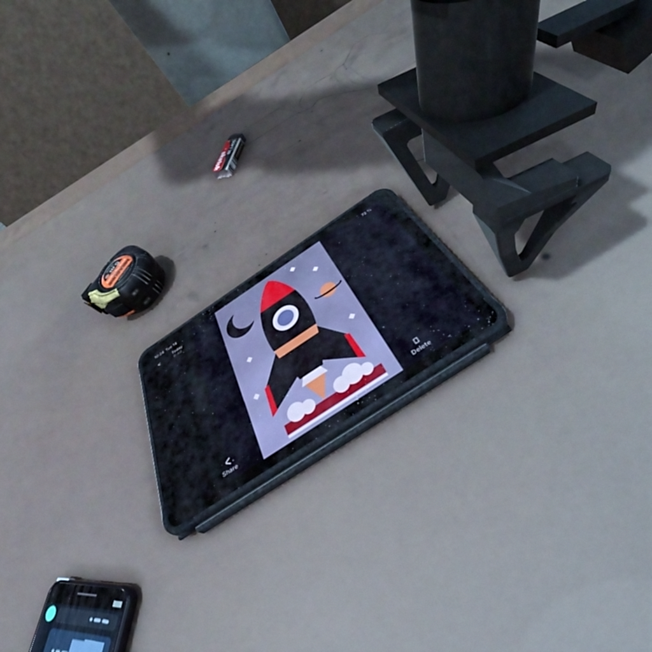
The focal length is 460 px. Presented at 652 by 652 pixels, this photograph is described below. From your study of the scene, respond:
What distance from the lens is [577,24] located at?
23.4 cm

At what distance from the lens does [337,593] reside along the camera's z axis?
9.90 inches

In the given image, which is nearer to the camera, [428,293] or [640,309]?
[640,309]

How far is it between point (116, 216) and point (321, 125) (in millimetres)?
282

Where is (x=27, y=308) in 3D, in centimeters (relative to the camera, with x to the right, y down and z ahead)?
(-35.9, -2.1, 55.8)

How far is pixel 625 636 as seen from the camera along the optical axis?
19.5 cm

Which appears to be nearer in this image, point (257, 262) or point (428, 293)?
point (428, 293)

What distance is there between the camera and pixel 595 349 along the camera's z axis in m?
0.258

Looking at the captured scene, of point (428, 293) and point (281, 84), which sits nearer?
point (428, 293)

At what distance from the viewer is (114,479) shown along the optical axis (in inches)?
14.24

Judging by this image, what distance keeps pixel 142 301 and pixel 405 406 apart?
27.9 cm

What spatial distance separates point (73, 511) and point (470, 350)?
32.4cm

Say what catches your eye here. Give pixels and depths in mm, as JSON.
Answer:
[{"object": "black tablet", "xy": [361, 342], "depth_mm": 311}]

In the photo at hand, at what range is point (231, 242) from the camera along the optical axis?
450 mm

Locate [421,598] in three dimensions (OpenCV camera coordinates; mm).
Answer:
(48, 137, 234)

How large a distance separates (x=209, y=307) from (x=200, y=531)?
0.178 meters

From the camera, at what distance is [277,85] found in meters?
0.569

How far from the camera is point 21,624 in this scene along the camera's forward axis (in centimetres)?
33.0
